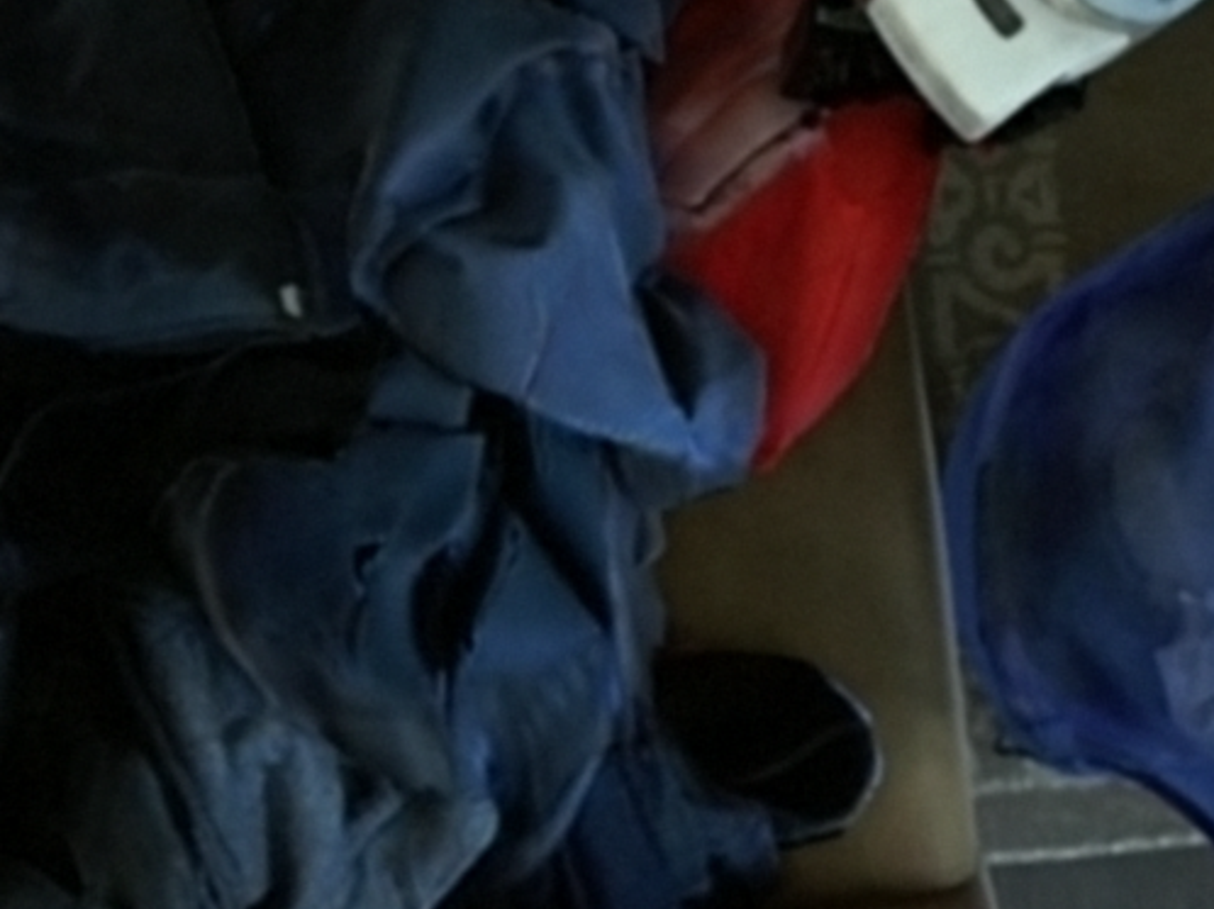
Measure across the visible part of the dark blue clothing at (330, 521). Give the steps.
Real span ≈ 26.6 cm
Edge pixels: (73, 395), (652, 680)
Span in pixels = √((652 − 73)² + (680 − 395)²) = 645 px
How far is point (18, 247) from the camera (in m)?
0.442
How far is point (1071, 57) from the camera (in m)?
0.449
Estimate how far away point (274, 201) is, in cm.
46.9
